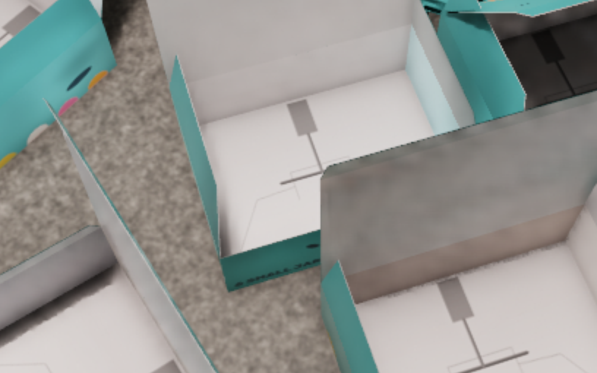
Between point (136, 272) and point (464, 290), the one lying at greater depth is point (464, 290).
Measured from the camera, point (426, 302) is 0.68m away.
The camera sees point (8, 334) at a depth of 0.67m.
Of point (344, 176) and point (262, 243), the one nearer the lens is point (344, 176).
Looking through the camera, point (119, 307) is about 0.68m away.
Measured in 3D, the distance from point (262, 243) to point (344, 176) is 0.22m.
